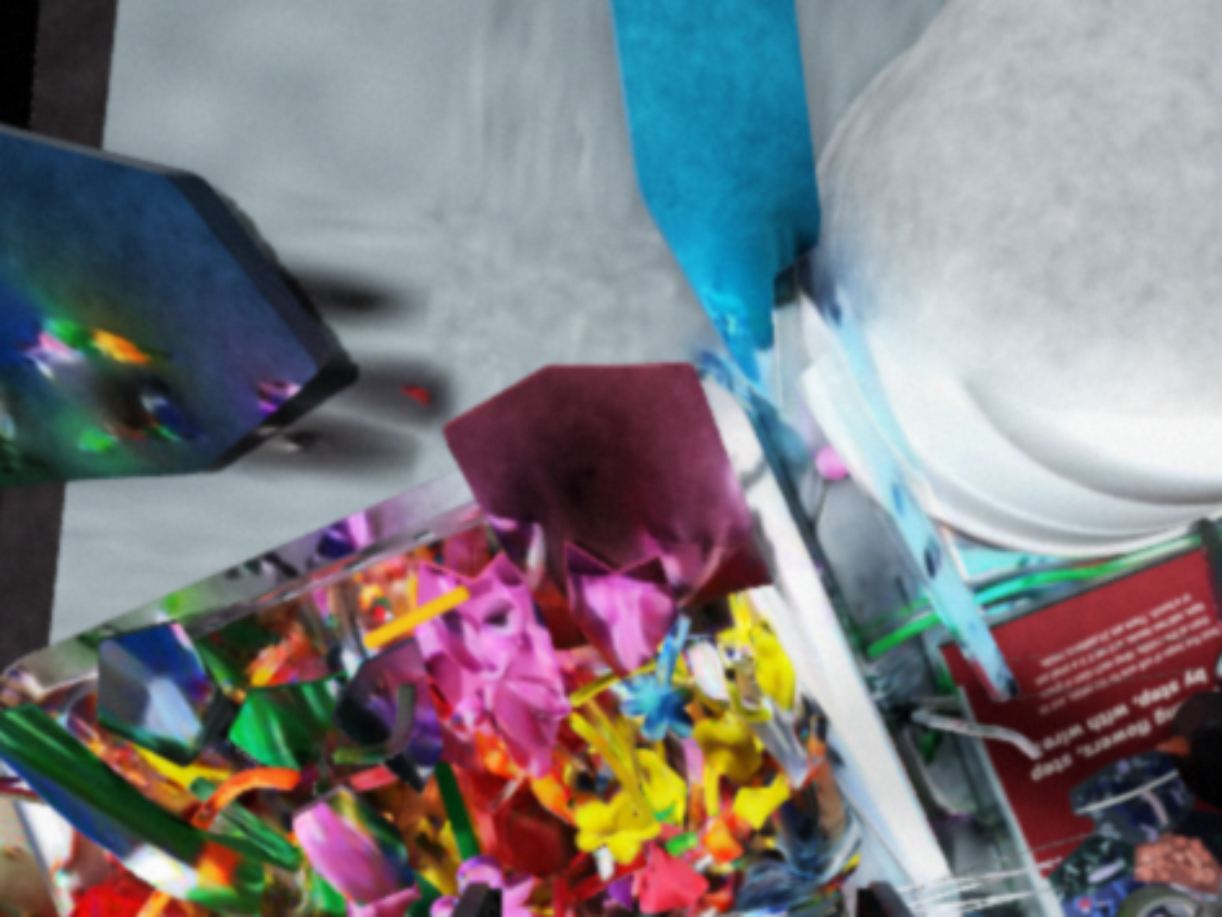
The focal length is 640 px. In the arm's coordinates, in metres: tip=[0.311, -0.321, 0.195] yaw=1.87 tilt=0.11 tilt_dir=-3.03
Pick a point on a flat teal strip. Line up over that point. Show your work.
Flat teal strip: at (705, 148)
Going straight down, the gripper lands at: (650, 720)
Gap right in the image ≈ 0.032 m
Gap up in the image ≈ 0.304 m
Image right, in the arm's axes = (cos(yaw), sin(yaw)) = (cos(1.87), sin(1.87)) = (-0.295, 0.956)
Image up, in the arm's axes = (-sin(yaw), cos(yaw)) = (-0.956, -0.295)
Move = gap right × image right + gap up × image up = 0.032 × (-0.295, 0.956) + 0.304 × (-0.956, -0.295) = (-0.300, -0.059) m
Goal = tip + move = (0.311, -0.321) + (-0.300, -0.059) = (0.011, -0.380) m
Length of the move = √((-0.300)² + (-0.059)²) = 0.306 m
Already lined up (within 0.02 m)? 0.306 ≥ 0.02, so no
